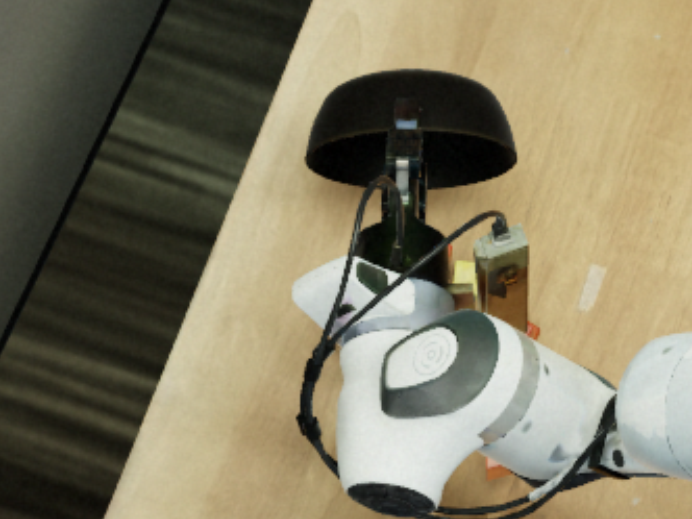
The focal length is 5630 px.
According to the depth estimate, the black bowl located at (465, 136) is 4.63 m from the camera.
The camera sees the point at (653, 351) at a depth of 4.11 m.
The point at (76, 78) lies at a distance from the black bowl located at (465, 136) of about 0.75 m.
